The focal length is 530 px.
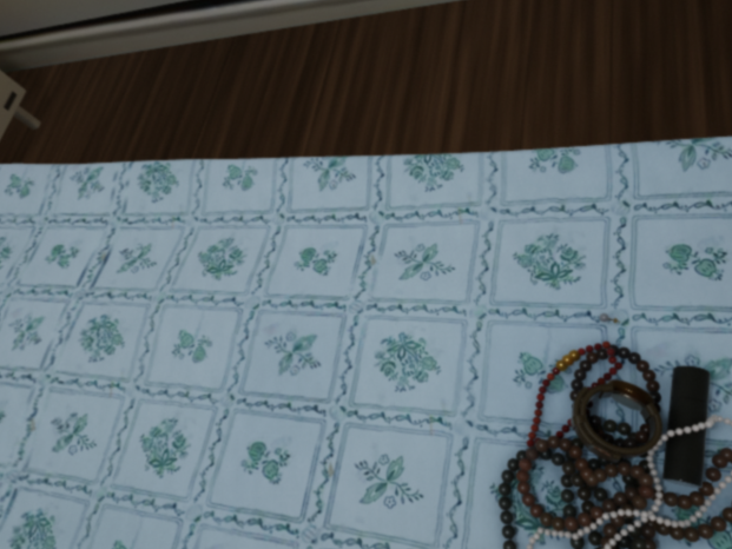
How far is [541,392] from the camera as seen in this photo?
355 millimetres

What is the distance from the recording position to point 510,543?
321mm

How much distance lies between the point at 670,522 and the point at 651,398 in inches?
2.79

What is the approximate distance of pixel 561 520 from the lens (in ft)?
1.025

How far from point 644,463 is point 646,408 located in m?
0.035

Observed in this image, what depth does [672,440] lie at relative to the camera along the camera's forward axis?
30.2 centimetres

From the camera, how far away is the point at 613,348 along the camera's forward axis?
347mm

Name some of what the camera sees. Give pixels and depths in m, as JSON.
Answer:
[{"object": "brown watch", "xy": [585, 434], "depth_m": 0.313}, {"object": "red bead bracelet", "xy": [561, 364], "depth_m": 0.355}, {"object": "dark lipstick tube", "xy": [687, 451], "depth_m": 0.293}]

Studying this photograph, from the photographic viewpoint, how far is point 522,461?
0.335 m

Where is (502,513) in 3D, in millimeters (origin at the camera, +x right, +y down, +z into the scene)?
(90, 154, 330)

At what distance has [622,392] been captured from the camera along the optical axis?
314 millimetres

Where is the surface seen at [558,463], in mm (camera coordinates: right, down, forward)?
(125, 121, 326)

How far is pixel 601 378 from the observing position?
0.343 meters

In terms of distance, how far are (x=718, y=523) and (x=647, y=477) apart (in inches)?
1.72

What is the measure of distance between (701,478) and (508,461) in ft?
0.372
